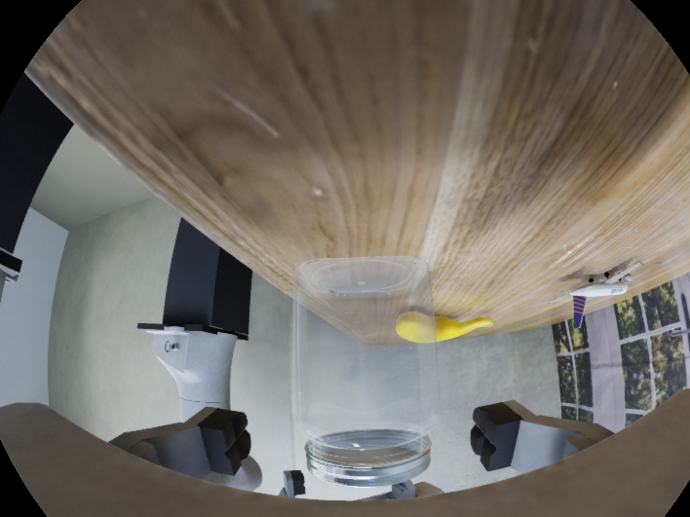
fingertips → the white toy airplane (inches):
9.9
the yellow banana left-right relation to gripper:
right
horizontal and vertical end effector correction for the clear jar at x=359, y=302 (inches; use signs: + is right and down):
[0.0, -1.6]
